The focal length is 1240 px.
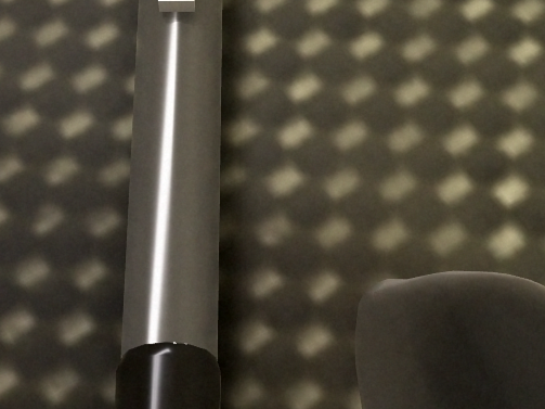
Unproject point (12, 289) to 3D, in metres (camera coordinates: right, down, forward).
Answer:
(-0.027, 0.009, 0.127)

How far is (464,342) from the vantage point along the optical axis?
0.204 ft

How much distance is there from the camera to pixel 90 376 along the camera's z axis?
0.402 ft

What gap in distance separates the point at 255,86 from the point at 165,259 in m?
0.030

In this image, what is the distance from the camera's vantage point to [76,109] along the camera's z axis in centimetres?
13.9

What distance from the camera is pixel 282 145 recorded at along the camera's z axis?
5.38 inches

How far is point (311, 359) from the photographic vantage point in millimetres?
124

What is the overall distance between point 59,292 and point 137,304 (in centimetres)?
1.3

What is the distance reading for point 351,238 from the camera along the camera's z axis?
0.429 feet

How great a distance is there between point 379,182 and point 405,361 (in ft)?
0.213

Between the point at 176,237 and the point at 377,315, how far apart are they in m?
0.041

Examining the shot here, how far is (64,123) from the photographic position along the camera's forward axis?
13.8 cm

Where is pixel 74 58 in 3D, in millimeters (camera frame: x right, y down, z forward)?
(-23, -17, 142)

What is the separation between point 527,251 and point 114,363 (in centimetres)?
4.5

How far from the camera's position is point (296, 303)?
0.417 feet

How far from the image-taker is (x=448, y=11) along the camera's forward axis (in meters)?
0.146

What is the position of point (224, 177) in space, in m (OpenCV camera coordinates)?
(-0.005, -0.003, 0.134)

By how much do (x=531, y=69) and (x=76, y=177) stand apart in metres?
0.053
